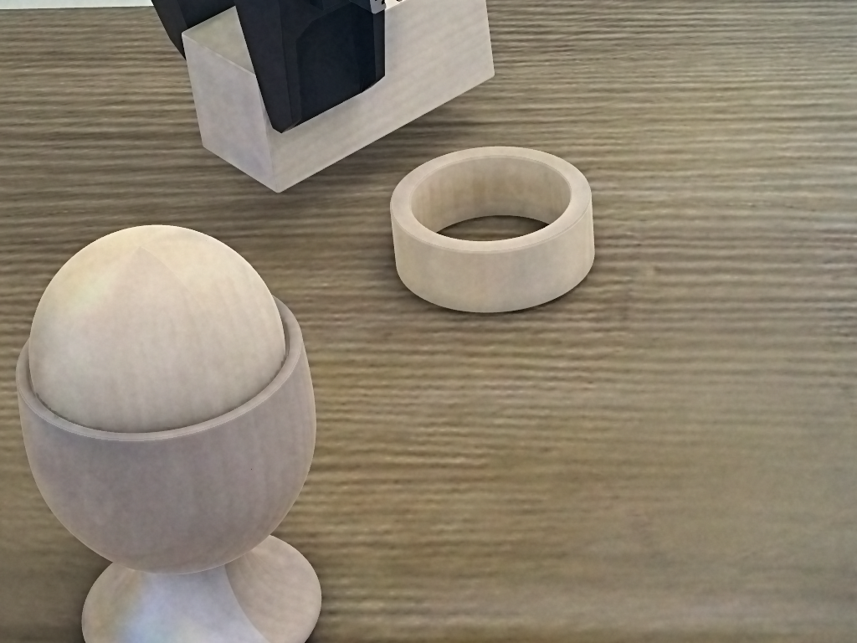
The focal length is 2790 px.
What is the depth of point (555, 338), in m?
0.561
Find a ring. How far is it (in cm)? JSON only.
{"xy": [570, 254], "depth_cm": 56.9}
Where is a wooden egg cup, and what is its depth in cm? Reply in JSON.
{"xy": [187, 482], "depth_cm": 45.1}
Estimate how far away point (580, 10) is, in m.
0.674
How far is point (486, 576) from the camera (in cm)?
50.2
